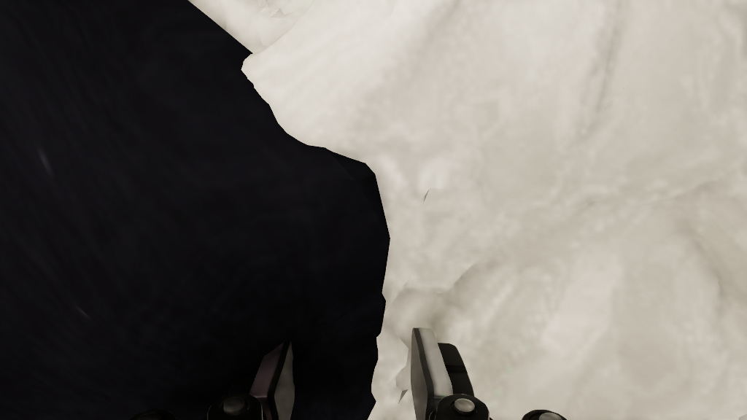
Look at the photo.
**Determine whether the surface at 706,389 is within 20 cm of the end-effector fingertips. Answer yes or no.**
Yes

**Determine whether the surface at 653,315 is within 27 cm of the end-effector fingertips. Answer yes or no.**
Yes

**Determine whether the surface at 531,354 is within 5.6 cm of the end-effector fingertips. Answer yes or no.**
No

